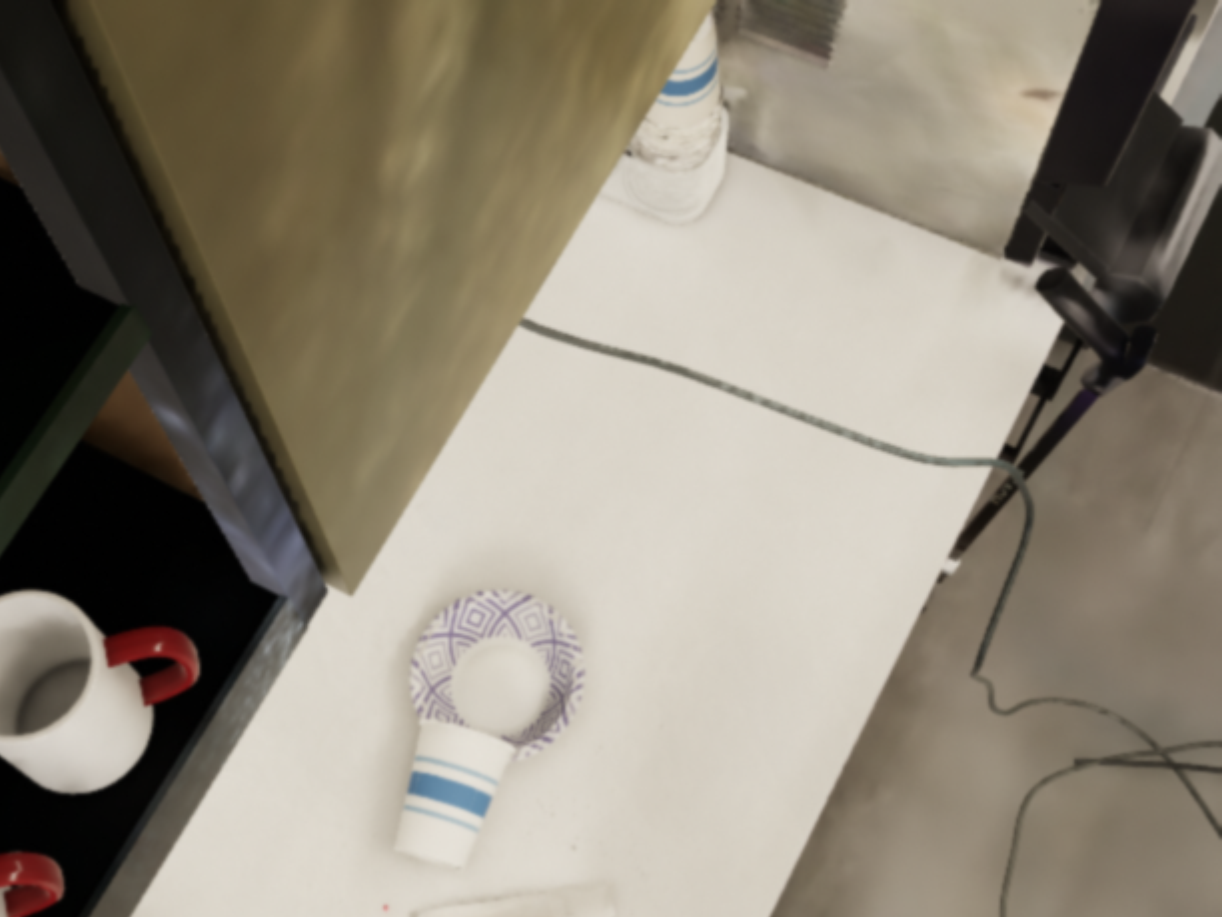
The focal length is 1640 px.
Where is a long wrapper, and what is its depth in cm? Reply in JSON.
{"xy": [542, 912], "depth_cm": 142.2}
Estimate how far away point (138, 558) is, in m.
0.867
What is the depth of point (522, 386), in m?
1.624
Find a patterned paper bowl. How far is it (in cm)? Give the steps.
Position in the image: (466, 650)
Endpoints: (425, 631), (576, 707)
Size in the image = √((576 − 425)² + (707 − 631)²) = 169 px
Actual size ≈ 15.5 cm
Distance from the camera = focal length × actual size / size in the image = 1640 × 15.5 / 169 = 150.4 cm
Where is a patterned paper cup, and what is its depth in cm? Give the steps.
Position in the image: (450, 814)
Endpoints: (409, 781), (489, 808)
Size in the image = √((489 − 409)² + (808 − 781)²) = 84 px
Actual size ≈ 7.3 cm
Distance from the camera = focal length × actual size / size in the image = 1640 × 7.3 / 84 = 142.5 cm
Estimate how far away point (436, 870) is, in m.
1.456
